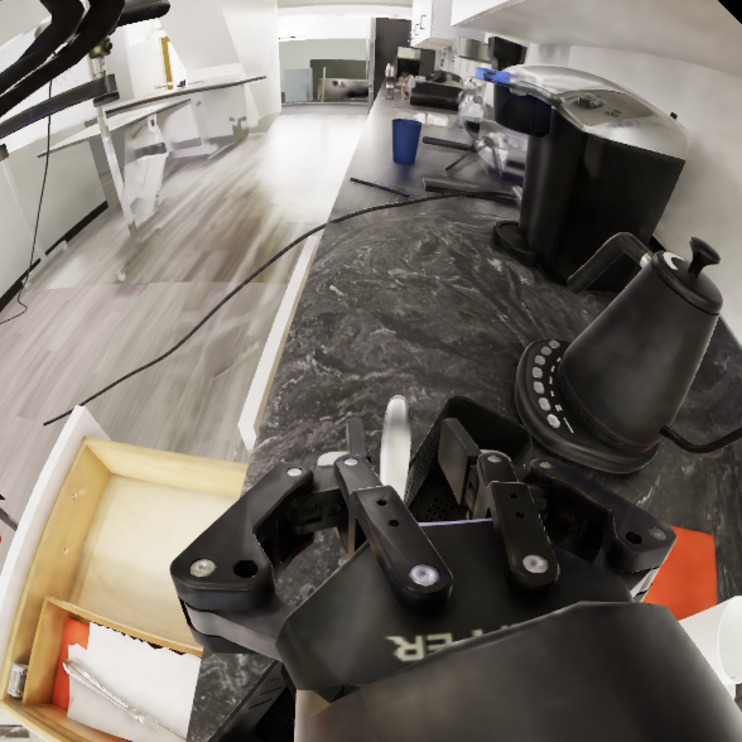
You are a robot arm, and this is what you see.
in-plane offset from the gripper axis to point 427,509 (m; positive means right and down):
[0.04, 0.11]
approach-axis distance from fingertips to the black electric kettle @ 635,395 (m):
0.09
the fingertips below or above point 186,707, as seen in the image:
above
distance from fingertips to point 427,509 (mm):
151
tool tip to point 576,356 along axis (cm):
16
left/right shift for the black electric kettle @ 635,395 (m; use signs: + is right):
0.23
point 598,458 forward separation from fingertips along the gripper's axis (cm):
11
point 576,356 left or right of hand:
right
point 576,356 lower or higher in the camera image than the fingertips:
higher
